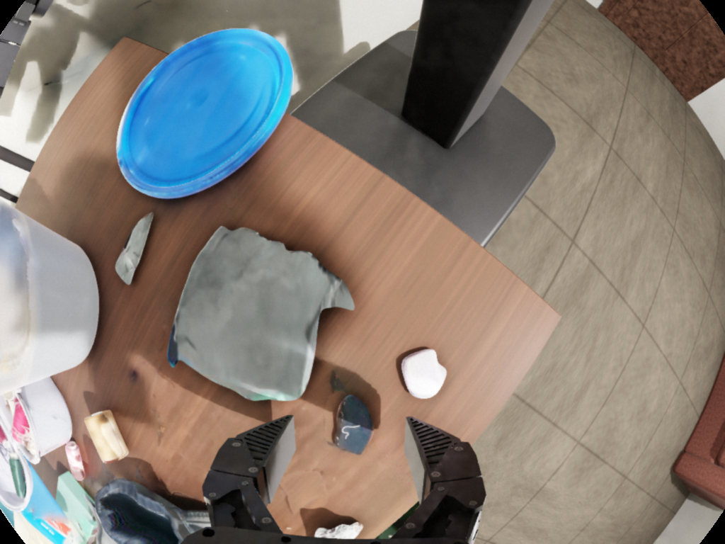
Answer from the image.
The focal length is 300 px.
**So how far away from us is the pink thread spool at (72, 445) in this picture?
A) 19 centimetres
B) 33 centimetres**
A) 19 centimetres

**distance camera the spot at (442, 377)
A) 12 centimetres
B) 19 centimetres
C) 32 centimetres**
B) 19 centimetres

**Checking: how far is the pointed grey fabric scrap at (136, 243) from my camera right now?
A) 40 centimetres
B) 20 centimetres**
B) 20 centimetres

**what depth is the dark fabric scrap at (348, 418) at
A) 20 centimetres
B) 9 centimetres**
A) 20 centimetres

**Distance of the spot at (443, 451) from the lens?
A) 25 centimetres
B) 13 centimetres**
B) 13 centimetres

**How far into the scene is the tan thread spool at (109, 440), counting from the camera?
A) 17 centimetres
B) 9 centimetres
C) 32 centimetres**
A) 17 centimetres

